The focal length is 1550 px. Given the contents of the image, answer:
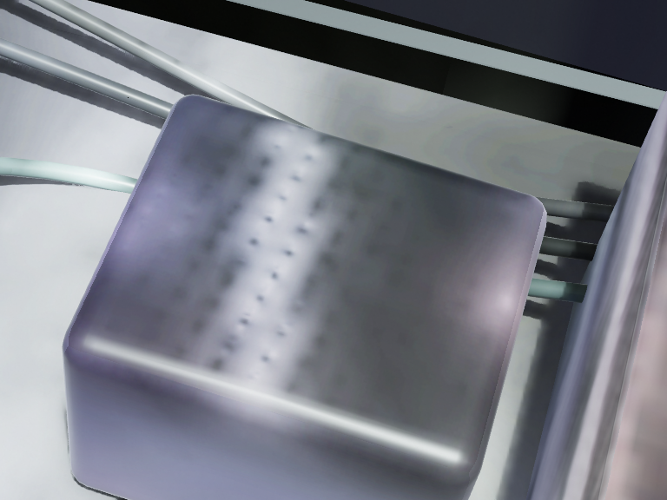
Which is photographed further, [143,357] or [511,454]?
[511,454]

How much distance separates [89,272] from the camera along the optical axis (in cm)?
42.4

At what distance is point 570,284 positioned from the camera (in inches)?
16.14

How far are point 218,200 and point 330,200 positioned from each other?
0.085 ft

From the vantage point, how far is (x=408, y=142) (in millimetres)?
462

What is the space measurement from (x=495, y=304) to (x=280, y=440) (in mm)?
58

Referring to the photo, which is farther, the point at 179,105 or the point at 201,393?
the point at 179,105

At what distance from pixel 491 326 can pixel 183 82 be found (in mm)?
160

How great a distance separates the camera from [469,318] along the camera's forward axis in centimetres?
34.6

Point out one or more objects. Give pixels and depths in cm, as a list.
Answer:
- grey box [295, 273]: 34.7 cm

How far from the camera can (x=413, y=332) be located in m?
0.342

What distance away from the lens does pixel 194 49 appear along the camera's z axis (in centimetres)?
47.3

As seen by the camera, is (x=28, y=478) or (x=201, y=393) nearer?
(x=201, y=393)

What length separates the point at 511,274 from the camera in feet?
1.160

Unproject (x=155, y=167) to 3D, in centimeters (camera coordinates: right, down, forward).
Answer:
(-4.1, -1.9, 36.0)

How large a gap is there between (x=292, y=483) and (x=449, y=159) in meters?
0.144

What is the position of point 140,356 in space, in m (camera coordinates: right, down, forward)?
(-0.041, 0.023, 0.331)

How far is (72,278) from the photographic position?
422 mm
